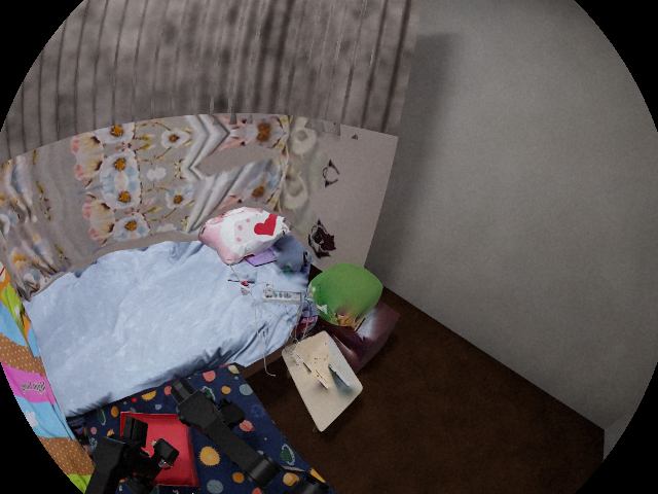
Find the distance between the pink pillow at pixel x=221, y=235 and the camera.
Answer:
about 117.2 cm
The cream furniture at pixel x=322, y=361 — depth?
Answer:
about 111.9 cm
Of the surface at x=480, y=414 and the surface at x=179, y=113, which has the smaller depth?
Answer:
the surface at x=179, y=113
